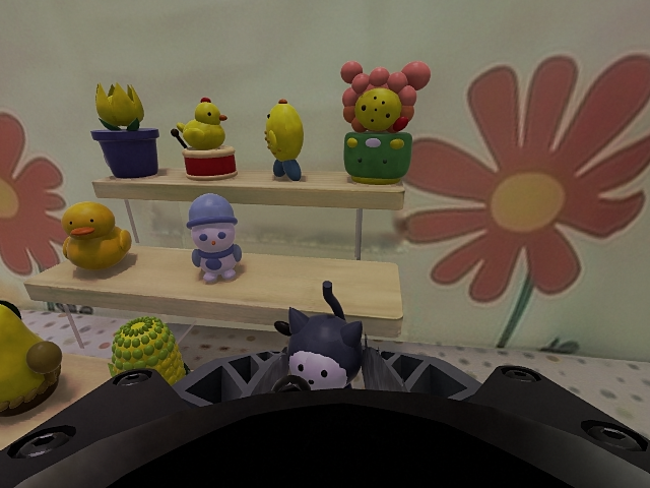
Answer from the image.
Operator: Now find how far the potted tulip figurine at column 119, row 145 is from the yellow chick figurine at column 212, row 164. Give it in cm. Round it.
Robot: 6cm
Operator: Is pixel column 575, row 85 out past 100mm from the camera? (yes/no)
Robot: yes
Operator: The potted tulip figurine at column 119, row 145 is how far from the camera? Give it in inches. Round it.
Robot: 8in
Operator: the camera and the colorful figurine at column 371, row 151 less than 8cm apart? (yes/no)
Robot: no
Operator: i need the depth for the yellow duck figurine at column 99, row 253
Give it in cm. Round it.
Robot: 16cm
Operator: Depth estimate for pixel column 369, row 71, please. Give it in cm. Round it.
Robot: 20cm
